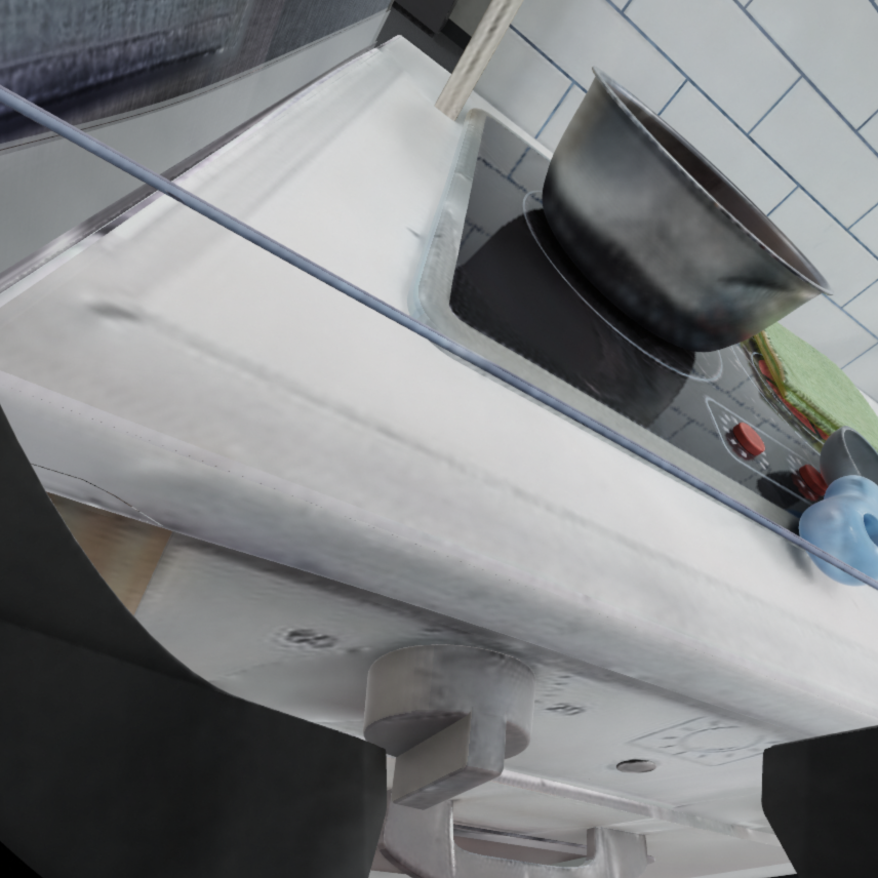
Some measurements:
(1) Which way to the dark metal container located at (668,206) from the tool tip, left or right?
Solution: Pretty sure it's right.
(2) Should the TCP slide left or right to align with the oven knob located at (444,710)?
Solution: Left, no doubt.
(3) I'm trying to aim at the spot at pixel (515,834) — tell me the sideways and up/down shift. Answer in cm.
Solution: Jog 1.0 centimetres left and 14.1 centimetres down.
(4) How far in front of the tool tip does the oven knob located at (444,710) sit along the gripper's pointing direction, ignoring sideways offset in cm?
Solution: Something like 1.6 centimetres.
(5) Approach-axis distance from fingertips to the dark metal container located at (668,206), please. Answer in cm.
Solution: Roughly 6.3 centimetres.
(6) What is the up/down distance the TCP must travel in the tool frame to align with the dark metal container located at (668,206) in cm?
Solution: Offset is 11.8 centimetres up.
(7) What vertical offset, in the gripper frame, lies between the oven knob located at (444,710) and the gripper's approach axis in cm?
Solution: Move 0.1 centimetres up.
